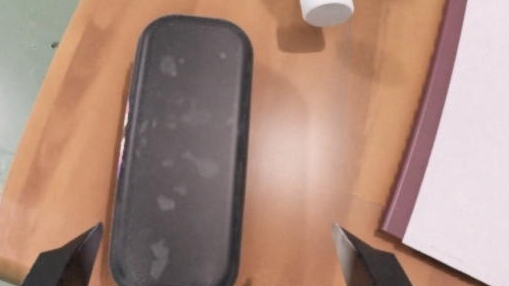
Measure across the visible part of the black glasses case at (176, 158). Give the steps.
Physical span: about 6.1 cm
Opposite edges: (120, 153), (246, 166)
Apparent span = sqrt((246 - 120)^2 + (166 - 153)^2) = 127 px
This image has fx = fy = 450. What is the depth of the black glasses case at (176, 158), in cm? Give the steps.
Depth = focal length * physical span / apparent span = 450 * 6.1 / 127 = 21.6 cm
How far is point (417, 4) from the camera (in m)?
0.29
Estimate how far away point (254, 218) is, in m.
0.24
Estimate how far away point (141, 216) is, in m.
0.20
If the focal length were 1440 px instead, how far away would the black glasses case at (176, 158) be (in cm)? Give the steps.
Depth = focal length * physical span / apparent span = 1440 * 6.1 / 127 = 69.2 cm
